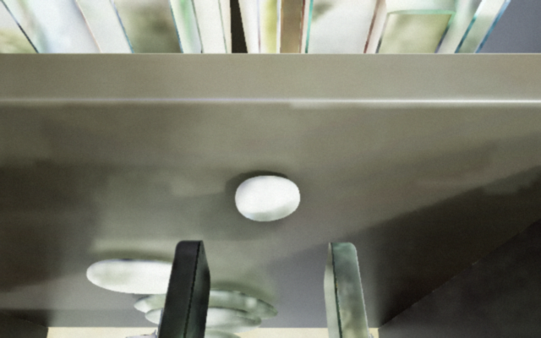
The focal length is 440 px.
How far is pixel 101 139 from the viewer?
0.124m

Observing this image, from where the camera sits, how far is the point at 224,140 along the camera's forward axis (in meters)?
0.125

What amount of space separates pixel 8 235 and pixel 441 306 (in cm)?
24.6

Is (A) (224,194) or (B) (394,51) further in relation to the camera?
(B) (394,51)

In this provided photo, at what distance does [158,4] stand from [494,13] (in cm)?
17.2

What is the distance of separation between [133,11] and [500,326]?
25.2 cm

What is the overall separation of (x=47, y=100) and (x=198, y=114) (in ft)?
0.120

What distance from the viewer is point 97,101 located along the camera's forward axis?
0.109 metres

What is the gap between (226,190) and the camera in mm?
154

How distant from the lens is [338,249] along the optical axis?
0.380ft

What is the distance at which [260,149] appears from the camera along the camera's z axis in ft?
0.423

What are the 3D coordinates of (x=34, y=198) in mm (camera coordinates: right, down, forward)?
(-86, 11, 161)

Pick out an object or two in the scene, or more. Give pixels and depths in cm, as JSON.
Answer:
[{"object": "smooth oval pebble", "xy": [131, 273], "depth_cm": 21.4}, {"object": "small white pebble", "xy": [264, 191], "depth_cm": 13.5}]

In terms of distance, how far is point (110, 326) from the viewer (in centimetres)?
44.6

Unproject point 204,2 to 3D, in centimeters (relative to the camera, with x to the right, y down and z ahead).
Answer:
(-4.1, -10.5, 27.8)

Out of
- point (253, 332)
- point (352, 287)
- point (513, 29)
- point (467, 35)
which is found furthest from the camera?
point (253, 332)

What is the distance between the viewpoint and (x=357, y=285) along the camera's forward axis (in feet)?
0.354

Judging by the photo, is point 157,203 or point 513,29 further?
point 513,29
